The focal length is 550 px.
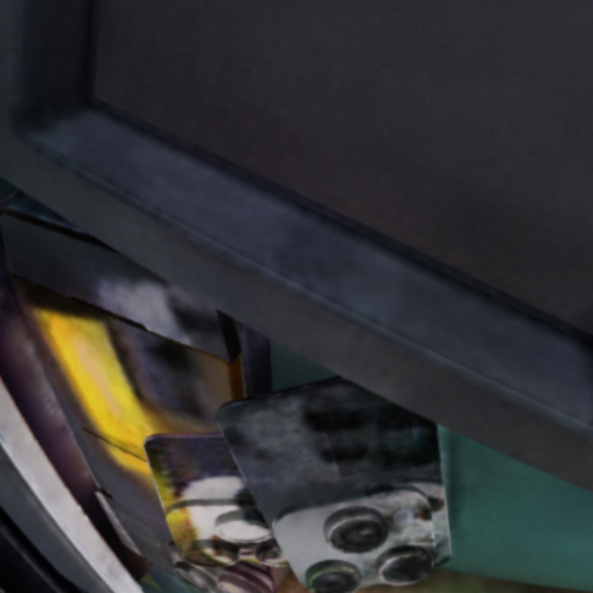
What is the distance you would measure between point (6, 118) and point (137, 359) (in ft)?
0.184

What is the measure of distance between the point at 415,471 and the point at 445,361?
0.052m

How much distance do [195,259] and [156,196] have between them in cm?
1.1

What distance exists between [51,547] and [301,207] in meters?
0.186

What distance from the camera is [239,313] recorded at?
0.242 feet

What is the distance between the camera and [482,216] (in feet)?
0.223

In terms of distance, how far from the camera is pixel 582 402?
6.1cm

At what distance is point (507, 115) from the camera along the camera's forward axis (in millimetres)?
59

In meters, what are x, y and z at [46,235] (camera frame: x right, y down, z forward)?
(-0.051, -0.011, 0.104)

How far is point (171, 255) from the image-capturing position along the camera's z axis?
7.4cm

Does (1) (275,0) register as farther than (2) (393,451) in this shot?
No

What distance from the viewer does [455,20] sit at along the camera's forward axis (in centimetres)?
5.5

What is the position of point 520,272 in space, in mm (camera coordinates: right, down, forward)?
(30, -3, 70)

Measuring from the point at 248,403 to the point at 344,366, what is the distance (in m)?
0.032

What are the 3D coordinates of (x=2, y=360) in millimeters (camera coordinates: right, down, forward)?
(-83, 20, 141)

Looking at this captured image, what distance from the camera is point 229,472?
0.377ft

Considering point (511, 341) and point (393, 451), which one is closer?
point (511, 341)

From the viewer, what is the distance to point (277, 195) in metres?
0.080

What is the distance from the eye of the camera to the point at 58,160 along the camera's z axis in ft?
0.248
